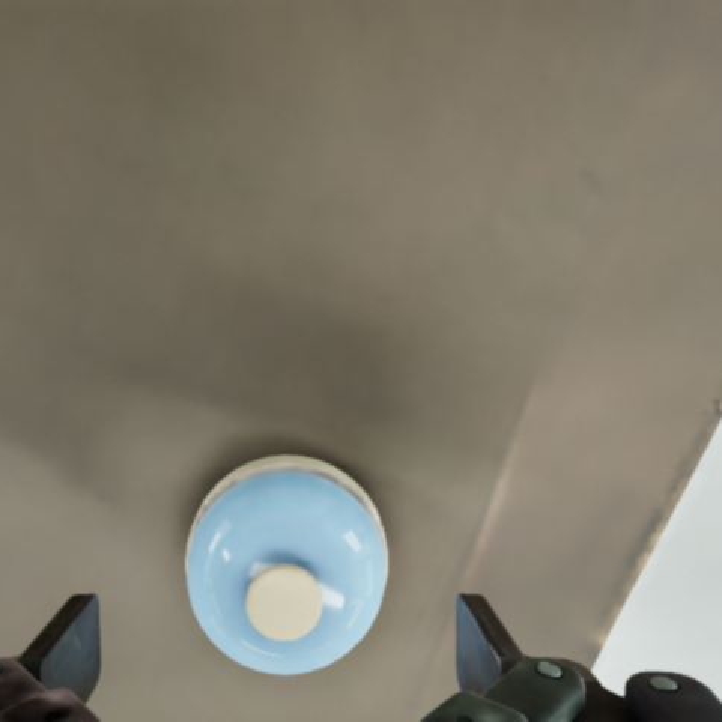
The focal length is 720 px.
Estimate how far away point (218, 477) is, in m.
0.237
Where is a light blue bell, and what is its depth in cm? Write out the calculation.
Location: (307, 519)
Endpoints: (286, 456), (286, 675)
Apparent span = 675 - 456 = 219 px
Real span: about 6.3 cm
Depth = focal length * real span / apparent span = 720 * 6.3 / 219 = 20.7 cm
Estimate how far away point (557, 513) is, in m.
0.239
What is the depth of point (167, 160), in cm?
23.0
